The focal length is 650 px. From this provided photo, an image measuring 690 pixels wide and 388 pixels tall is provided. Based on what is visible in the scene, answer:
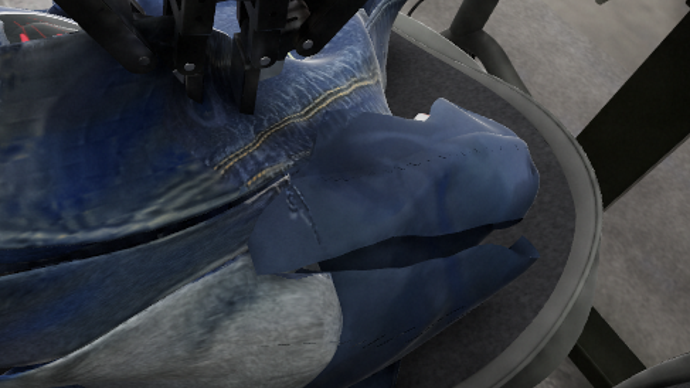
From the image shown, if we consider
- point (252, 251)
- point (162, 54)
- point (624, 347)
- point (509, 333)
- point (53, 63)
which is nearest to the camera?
point (53, 63)

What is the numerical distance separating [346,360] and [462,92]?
0.27 m

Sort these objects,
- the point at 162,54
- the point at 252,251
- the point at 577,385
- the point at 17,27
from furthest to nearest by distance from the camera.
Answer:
1. the point at 577,385
2. the point at 17,27
3. the point at 252,251
4. the point at 162,54

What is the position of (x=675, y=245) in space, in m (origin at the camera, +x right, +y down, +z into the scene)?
(0.567, 0.089, 1.135)

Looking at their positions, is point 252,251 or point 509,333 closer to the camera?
point 252,251

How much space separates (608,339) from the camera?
2.900 ft

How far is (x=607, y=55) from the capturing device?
4.481ft

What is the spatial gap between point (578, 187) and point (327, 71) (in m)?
0.18

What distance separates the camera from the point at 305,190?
0.943 ft

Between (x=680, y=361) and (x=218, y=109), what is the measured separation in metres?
0.25

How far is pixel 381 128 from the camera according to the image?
326 mm

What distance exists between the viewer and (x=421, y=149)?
321 millimetres

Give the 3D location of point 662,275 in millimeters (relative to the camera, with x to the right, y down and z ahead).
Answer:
(526, 136, 1094)

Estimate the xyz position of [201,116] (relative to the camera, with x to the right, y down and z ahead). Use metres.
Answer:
(-0.063, -0.034, 0.284)

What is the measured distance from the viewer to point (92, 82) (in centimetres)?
24.6

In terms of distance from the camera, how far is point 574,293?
1.284 feet

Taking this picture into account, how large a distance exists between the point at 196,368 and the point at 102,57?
14.4 centimetres

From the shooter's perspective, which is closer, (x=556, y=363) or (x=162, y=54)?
(x=162, y=54)

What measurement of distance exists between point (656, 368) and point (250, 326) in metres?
0.21

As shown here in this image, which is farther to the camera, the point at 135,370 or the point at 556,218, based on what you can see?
the point at 556,218

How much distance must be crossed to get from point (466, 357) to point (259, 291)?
166 millimetres

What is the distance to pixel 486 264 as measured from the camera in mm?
318

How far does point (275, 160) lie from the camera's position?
11.44 inches
